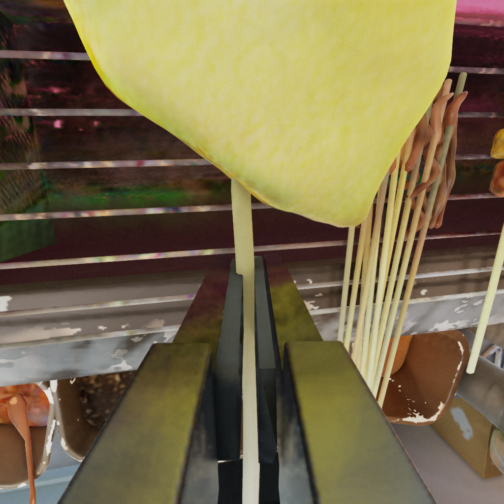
> Q: fingertip offset to the skewer located at column 368, row 372 in gripper frame?
A: left: 6.6 centimeters / up: 8.4 centimeters / forward: 6.2 centimeters
B: right: 6.6 centimeters / up: 8.4 centimeters / forward: 6.2 centimeters
C: left: 6.6 centimeters / down: 8.4 centimeters / forward: 6.2 centimeters
D: right: 6.6 centimeters / down: 8.4 centimeters / forward: 6.2 centimeters
D: right: 6.6 centimeters / down: 8.4 centimeters / forward: 6.2 centimeters
> Shift needed to aim at the spoon, excluding any forward motion?
A: right: 25.8 centimeters / down: 25.1 centimeters
B: left: 25.8 centimeters / up: 25.1 centimeters
C: left: 25.8 centimeters / down: 25.1 centimeters
D: right: 25.8 centimeters / up: 25.1 centimeters
C: left: 25.8 centimeters / down: 25.1 centimeters
> Forward gap along the approach axis between gripper tips and the spoon?
A: 29.1 centimeters
B: 18.6 centimeters
B: 18.6 centimeters
